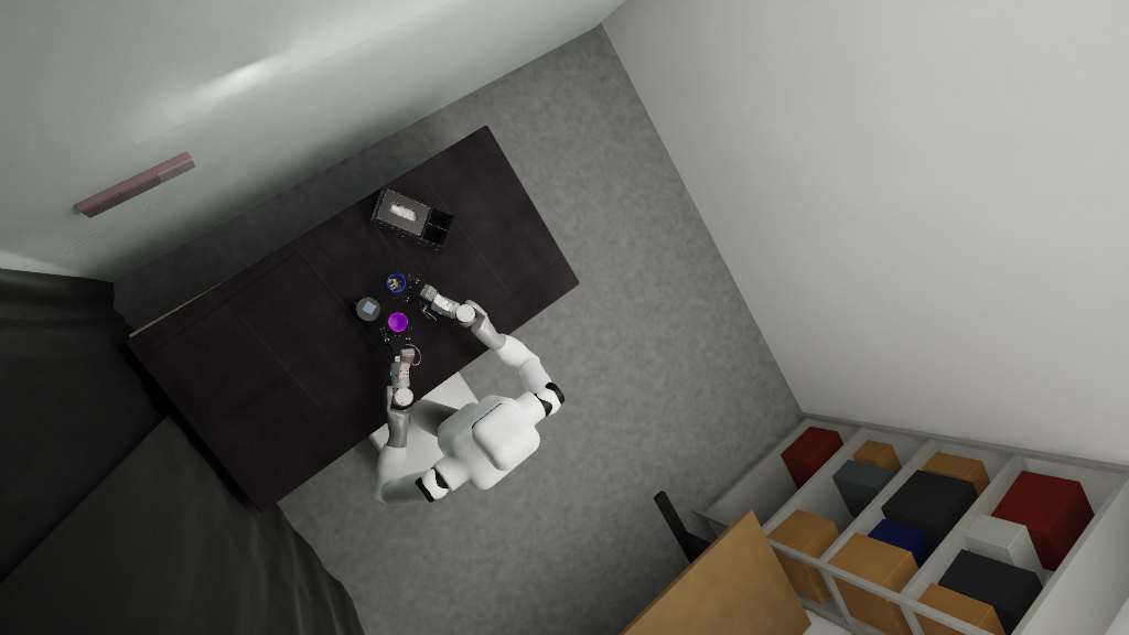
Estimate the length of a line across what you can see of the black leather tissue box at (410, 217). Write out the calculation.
Real size: about 27.1 cm
Edge pixels: (376, 204), (448, 233)
Size in pixels = sqrt((448 - 376)^2 + (233 - 204)^2) = 78 px
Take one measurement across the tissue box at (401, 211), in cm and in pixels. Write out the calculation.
Real size: about 16.0 cm
Edge pixels: (381, 203), (425, 221)
Size in pixels = sqrt((425 - 381)^2 + (221 - 203)^2) = 48 px
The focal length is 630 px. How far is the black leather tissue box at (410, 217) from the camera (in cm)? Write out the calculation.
Depth = focal length * real size / size in pixels = 630 * 27.1 / 78 = 218.9 cm
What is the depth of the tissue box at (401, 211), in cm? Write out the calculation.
Depth = focal length * real size / size in pixels = 630 * 16.0 / 48 = 210.0 cm
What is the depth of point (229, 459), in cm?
207.2
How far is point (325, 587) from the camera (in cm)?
253.7
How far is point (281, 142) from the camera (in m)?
1.989
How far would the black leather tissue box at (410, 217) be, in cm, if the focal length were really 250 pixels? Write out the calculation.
Depth = focal length * real size / size in pixels = 250 * 27.1 / 78 = 86.9 cm
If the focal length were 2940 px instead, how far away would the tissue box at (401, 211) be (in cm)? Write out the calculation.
Depth = focal length * real size / size in pixels = 2940 * 16.0 / 48 = 980.0 cm
